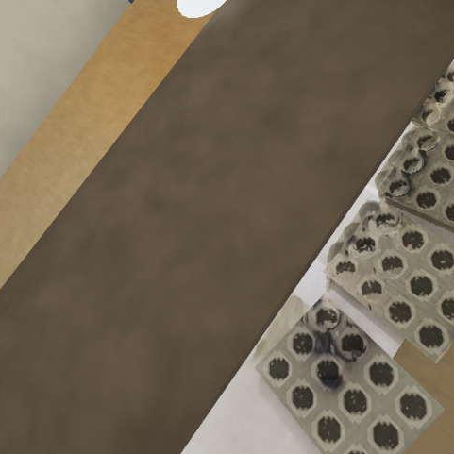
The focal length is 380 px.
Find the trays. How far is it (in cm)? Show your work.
Position in the image: (385, 416)
Opposite edges: (306, 434), (385, 352)
Apparent span = sqrt((385 - 306)**2 + (434 - 352)**2) = 114 px
Actual span ~ 44.4 cm
Distance from the camera = focal length * actual span / apparent span = 380 * 44.4 / 114 = 148.0 cm
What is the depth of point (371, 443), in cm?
141.2
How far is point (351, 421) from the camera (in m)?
1.46
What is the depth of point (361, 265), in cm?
164.8
